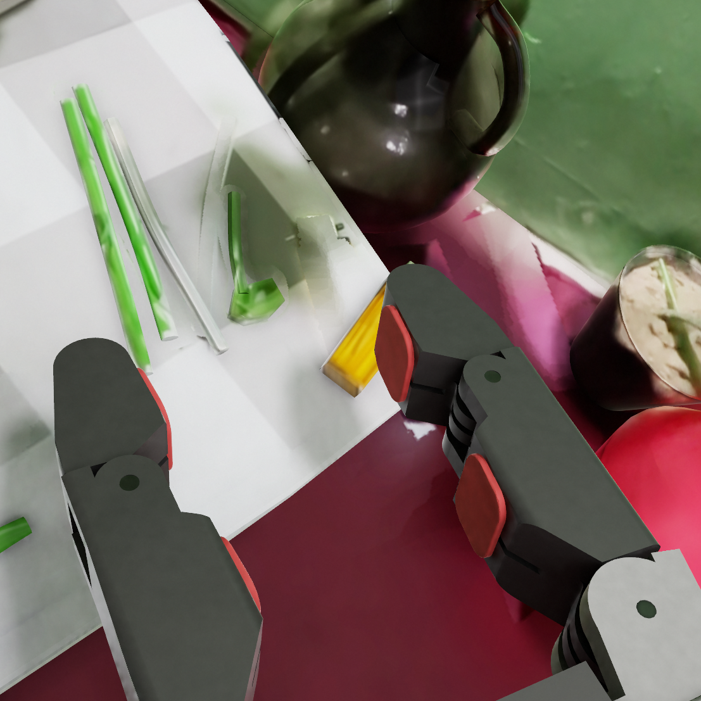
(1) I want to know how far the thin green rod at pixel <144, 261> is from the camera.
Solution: 42.5 cm
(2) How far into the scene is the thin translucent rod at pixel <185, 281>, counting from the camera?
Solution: 42.7 cm
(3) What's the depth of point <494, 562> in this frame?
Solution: 31.5 cm
